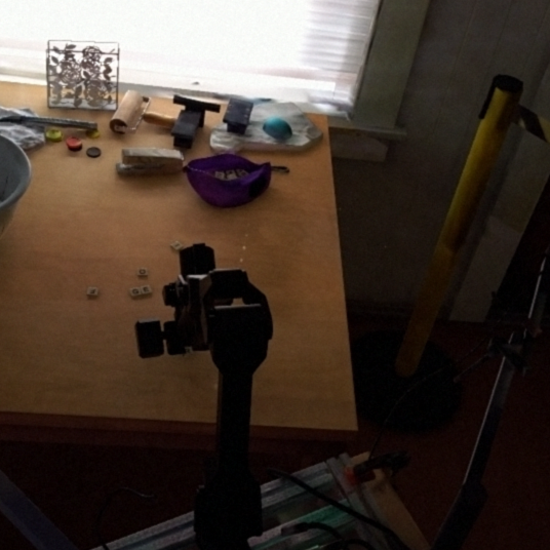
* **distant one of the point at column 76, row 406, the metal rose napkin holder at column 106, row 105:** The metal rose napkin holder at column 106, row 105
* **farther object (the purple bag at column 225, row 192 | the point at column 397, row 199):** The point at column 397, row 199
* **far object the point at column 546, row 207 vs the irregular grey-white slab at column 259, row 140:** The point at column 546, row 207
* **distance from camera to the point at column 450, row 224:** 7.1 feet
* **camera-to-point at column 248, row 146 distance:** 6.8 feet
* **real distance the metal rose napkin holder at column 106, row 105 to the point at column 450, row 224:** 2.8 feet
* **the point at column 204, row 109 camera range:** 6.8 feet
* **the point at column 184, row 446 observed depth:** 5.4 feet
